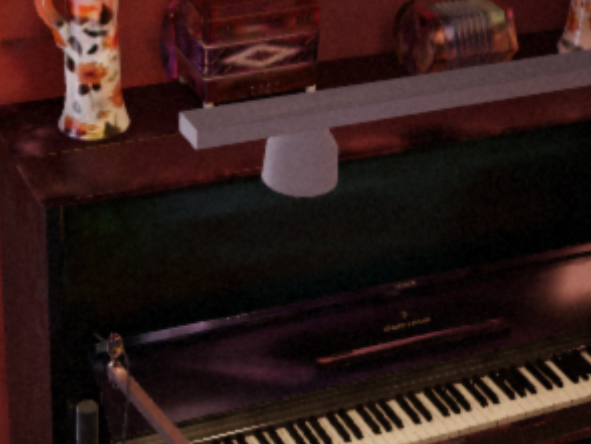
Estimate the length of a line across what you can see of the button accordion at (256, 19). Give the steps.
Actual size ≈ 34.2 cm
Opposite edges: (159, 32), (319, 12)
Apparent size = √((319 - 159)² + (32 - 12)²) = 161 px
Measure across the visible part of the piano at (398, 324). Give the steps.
Actual size ≈ 18.9 cm
Opposite edges: (390, 283), (408, 369)
Apparent size = √((408 - 390)² + (369 - 283)²) = 88 px
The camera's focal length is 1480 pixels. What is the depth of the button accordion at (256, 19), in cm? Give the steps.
Distance from the camera = focal length · actual size / apparent size = 1480 · 34.2 / 161 = 314.4 cm
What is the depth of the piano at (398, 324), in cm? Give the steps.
Distance from the camera = focal length · actual size / apparent size = 1480 · 18.9 / 88 = 317.9 cm
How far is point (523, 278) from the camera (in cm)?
328.6
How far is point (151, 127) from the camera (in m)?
2.94
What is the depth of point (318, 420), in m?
3.09
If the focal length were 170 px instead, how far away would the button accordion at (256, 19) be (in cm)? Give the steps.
Distance from the camera = focal length · actual size / apparent size = 170 · 34.2 / 161 = 36.1 cm
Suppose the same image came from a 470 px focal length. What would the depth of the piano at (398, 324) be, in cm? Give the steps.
Distance from the camera = focal length · actual size / apparent size = 470 · 18.9 / 88 = 100.9 cm
